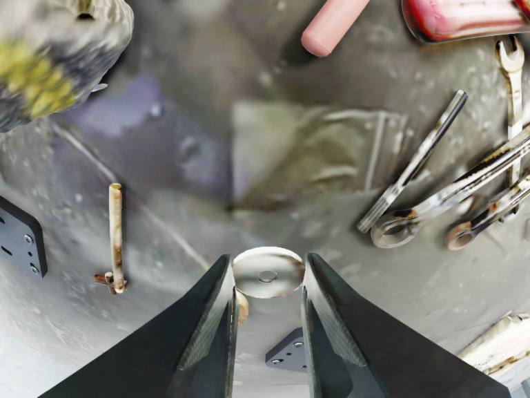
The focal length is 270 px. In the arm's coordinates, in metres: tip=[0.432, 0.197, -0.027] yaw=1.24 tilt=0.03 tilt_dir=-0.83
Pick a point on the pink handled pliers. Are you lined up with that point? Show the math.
Pink handled pliers: at (324, 30)
Spot straight below the gripper: (266, 201)
Gap right in the picture ≈ 0.023 m
Gap up in the picture ≈ 0.084 m
Picture right, in the arm's axes = (cos(yaw), sin(yaw)) = (cos(1.24), sin(1.24)) = (0.325, 0.946)
Picture up, in the arm's axes = (-sin(yaw), cos(yaw)) = (-0.946, 0.325)
Move = gap right * picture right + gap up * picture up = 0.023 * (0.325, 0.946) + 0.084 * (-0.946, 0.325) = (-0.072, 0.049) m
Goal = tip + move = (0.432, 0.197) + (-0.072, 0.049) = (0.360, 0.246) m
Length of the move = sqrt((-0.072)^2 + 0.049^2) = 0.087 m
Lined up (within 0.02 m)? 0.087 >= 0.02, so no
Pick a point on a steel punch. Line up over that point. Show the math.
Steel punch: at (402, 177)
Spot straight below the gripper: (266, 201)
Gap right in the picture ≈ 0.071 m
Gap up in the picture ≈ 0.017 m
Picture right, in the arm's axes = (cos(yaw), sin(yaw)) = (cos(1.24), sin(1.24)) = (0.325, 0.946)
Picture up, in the arm's axes = (-sin(yaw), cos(yaw)) = (-0.946, 0.325)
Move = gap right * picture right + gap up * picture up = 0.071 * (0.325, 0.946) + 0.017 * (-0.946, 0.325) = (0.007, 0.073) m
Goal = tip + move = (0.432, 0.197) + (0.007, 0.073) = (0.439, 0.270) m
Length of the move = sqrt(0.007^2 + 0.073^2) = 0.073 m
Already lined up (within 0.02 m)? 0.073 >= 0.02, so no
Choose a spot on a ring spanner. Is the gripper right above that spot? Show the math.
Ring spanner: at (466, 229)
Spot straight below the gripper: (266, 201)
Gap right in the picture ≈ 0.129 m
Gap up in the picture ≈ -0.017 m
Picture right, in the arm's axes = (cos(yaw), sin(yaw)) = (cos(1.24), sin(1.24)) = (0.325, 0.946)
Picture up, in the arm's axes = (-sin(yaw), cos(yaw)) = (-0.946, 0.325)
Move = gap right * picture right + gap up * picture up = 0.129 * (0.325, 0.946) + (-0.017) * (-0.946, 0.325) = (0.058, 0.117) m
Goal = tip + move = (0.432, 0.197) + (0.058, 0.117) = (0.490, 0.314) m
Length of the move = sqrt(0.058^2 + 0.117^2) = 0.131 m
Lined up (within 0.02 m)? 0.131 >= 0.02, so no
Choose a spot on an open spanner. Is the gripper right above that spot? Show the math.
Open spanner: at (508, 72)
Spot straight below the gripper: (266, 201)
Gap right in the picture ≈ 0.136 m
Gap up in the picture ≈ 0.085 m
Picture right, in the arm's axes = (cos(yaw), sin(yaw)) = (cos(1.24), sin(1.24)) = (0.325, 0.946)
Picture up, in the arm's axes = (-sin(yaw), cos(yaw)) = (-0.946, 0.325)
Move = gap right * picture right + gap up * picture up = 0.136 * (0.325, 0.946) + 0.085 * (-0.946, 0.325) = (-0.036, 0.156) m
Goal = tip + move = (0.432, 0.197) + (-0.036, 0.156) = (0.396, 0.353) m
Length of the move = sqrt((-0.036)^2 + 0.156^2) = 0.160 m
Lined up (within 0.02 m)? 0.160 >= 0.02, so no
